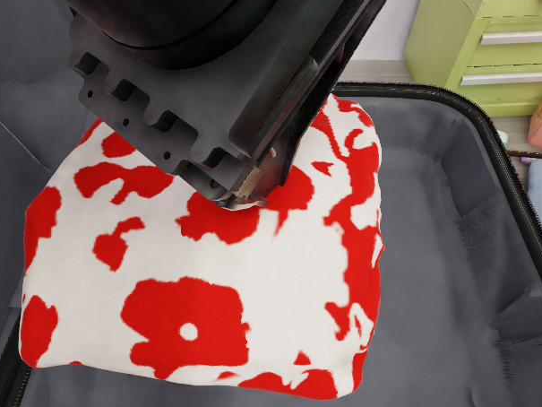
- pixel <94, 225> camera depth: 19 centimeters
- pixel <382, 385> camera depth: 33 centimeters
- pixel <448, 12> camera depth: 49 centimeters
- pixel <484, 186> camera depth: 38 centimeters
